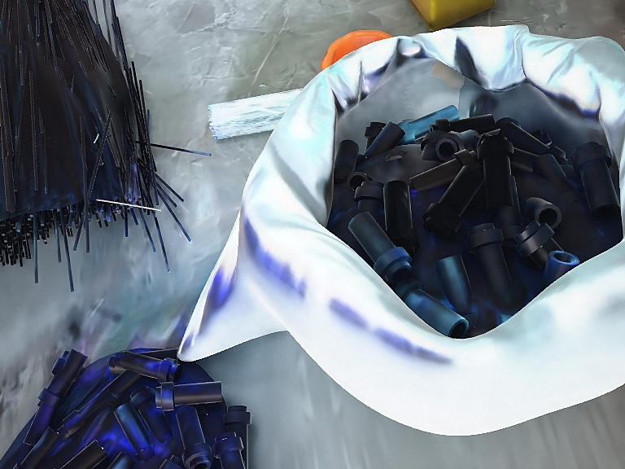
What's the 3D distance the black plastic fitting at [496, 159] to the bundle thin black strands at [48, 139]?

~39.8 cm

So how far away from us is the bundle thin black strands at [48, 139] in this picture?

~60.4 cm

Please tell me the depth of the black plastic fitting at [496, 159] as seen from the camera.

~45.6 cm

